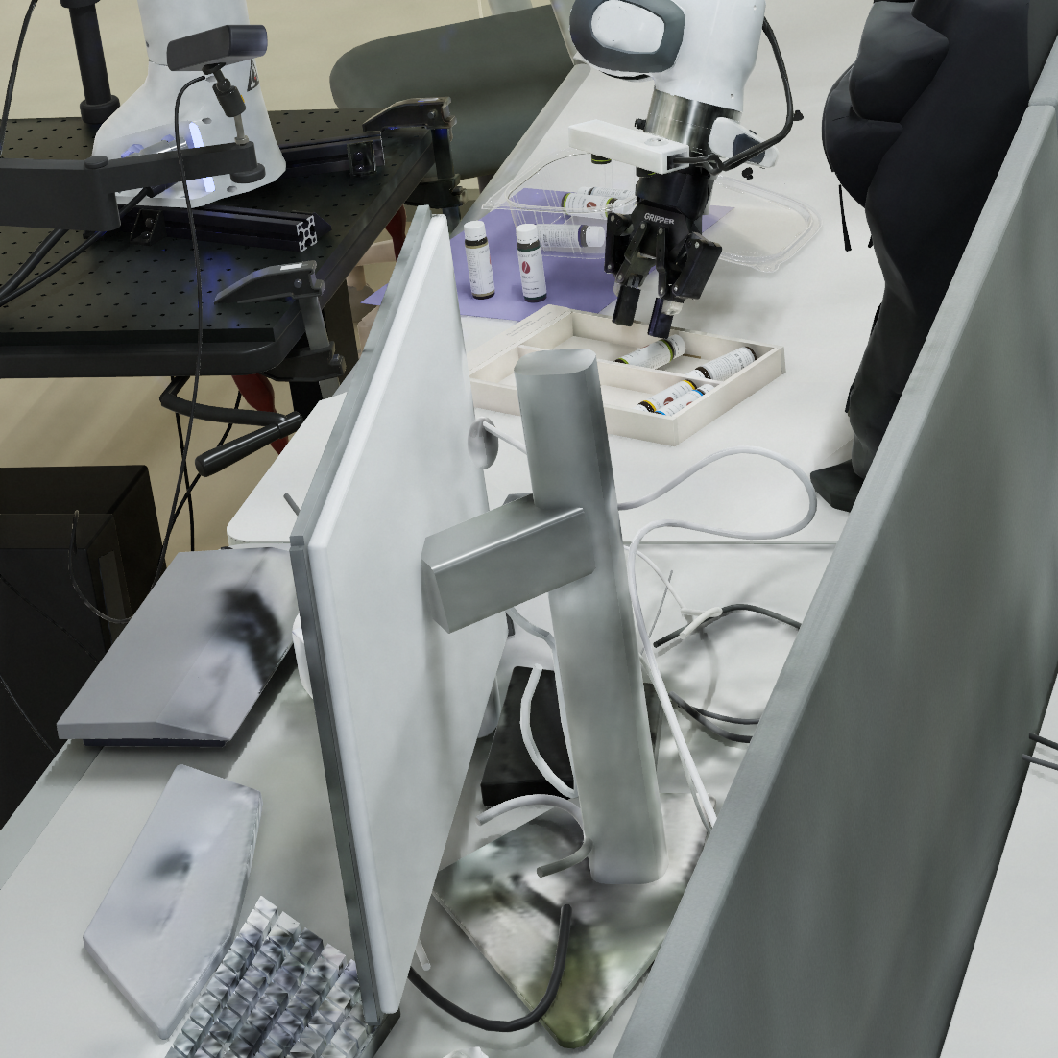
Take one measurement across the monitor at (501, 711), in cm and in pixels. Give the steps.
True span ≈ 63.8 cm
Edge pixels: (420, 205), (555, 1040)
Apparent span = √((555 − 420)² + (1040 − 205)²) = 846 px
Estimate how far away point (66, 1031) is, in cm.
289.3
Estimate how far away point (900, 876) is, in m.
2.624
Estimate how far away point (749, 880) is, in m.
2.225
